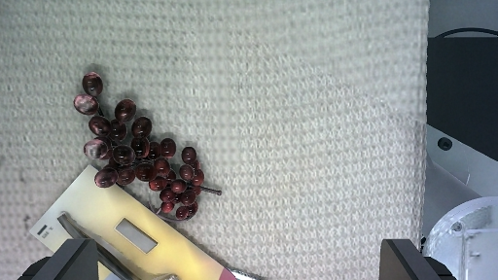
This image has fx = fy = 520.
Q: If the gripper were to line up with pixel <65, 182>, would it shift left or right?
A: left
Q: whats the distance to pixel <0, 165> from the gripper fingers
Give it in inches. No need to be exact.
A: 15
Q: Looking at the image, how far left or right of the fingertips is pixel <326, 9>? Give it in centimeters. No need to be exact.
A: 7 to the right
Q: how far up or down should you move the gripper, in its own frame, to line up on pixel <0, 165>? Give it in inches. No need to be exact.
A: 2 down
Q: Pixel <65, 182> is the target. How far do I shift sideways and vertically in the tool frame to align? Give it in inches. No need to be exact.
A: 6 to the left; 3 down
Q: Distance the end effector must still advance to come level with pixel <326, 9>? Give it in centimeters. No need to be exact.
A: 31
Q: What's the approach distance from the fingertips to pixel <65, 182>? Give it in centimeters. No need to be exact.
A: 31
